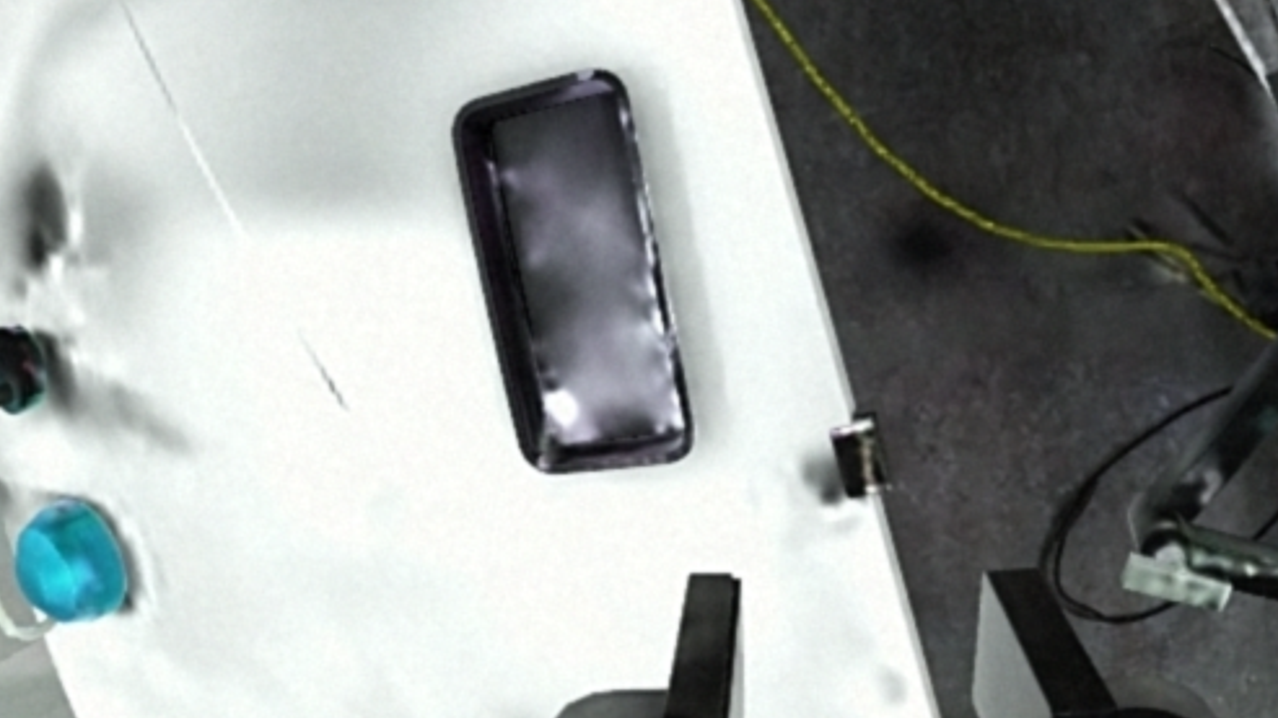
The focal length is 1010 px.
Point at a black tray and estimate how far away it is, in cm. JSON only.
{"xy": [581, 374], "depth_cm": 62.1}
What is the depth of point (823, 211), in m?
1.373
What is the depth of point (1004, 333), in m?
1.338
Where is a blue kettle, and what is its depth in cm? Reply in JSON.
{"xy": [68, 576], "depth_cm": 70.4}
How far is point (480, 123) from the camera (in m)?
0.604
